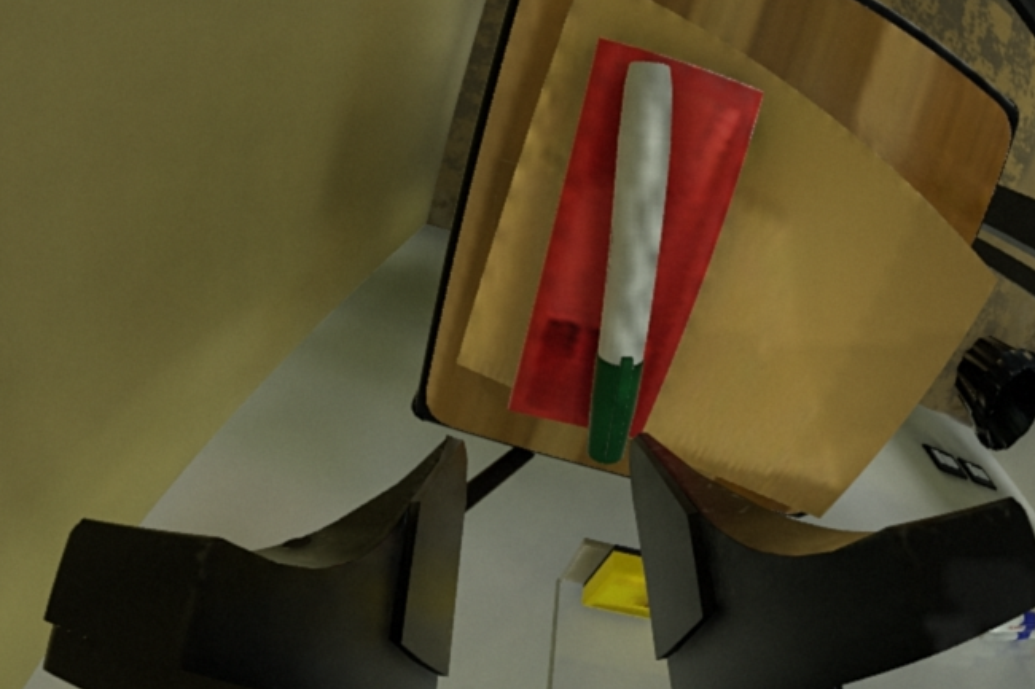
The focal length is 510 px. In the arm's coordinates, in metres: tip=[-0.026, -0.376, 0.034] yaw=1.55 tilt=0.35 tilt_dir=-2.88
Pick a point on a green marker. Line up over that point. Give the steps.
Green marker: at (647, 121)
Where the gripper would land: (555, 348)
Gap right in the image ≈ 0.029 m
Gap up in the image ≈ 0.082 m
Image right, in the arm's axes = (cos(yaw), sin(yaw)) = (cos(1.55), sin(1.55)) = (0.021, 1.000)
Image up, in the arm's axes = (-sin(yaw), cos(yaw)) = (-1.000, 0.021)
Move = gap right × image right + gap up × image up = 0.029 × (0.021, 1.000) + 0.082 × (-1.000, 0.021) = (-0.081, 0.031) m
Target = tip + move = (-0.026, -0.376) + (-0.081, 0.031) = (-0.107, -0.345) m
Distance to move = √((-0.081)² + 0.031²) = 0.087 m
Lined up to begin with (within 0.02 m)? 0.087 ≥ 0.02, so no
